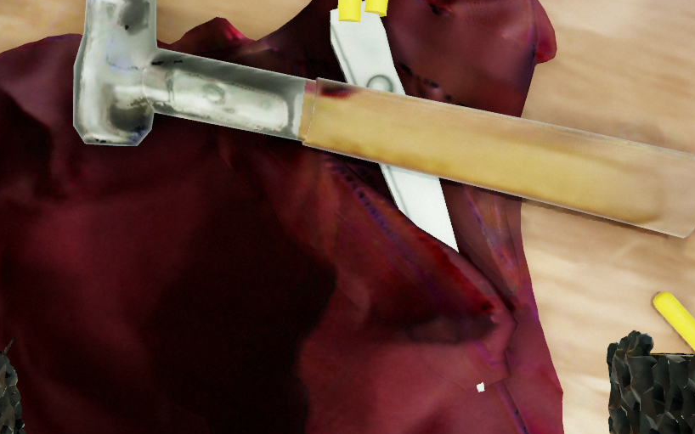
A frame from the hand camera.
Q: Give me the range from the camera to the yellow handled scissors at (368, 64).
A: ~34.3 centimeters
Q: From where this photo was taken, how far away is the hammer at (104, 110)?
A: ~30.1 centimeters
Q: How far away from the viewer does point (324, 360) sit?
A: ~32.7 centimeters
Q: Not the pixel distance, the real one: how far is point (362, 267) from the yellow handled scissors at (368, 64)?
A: ~7.8 centimeters
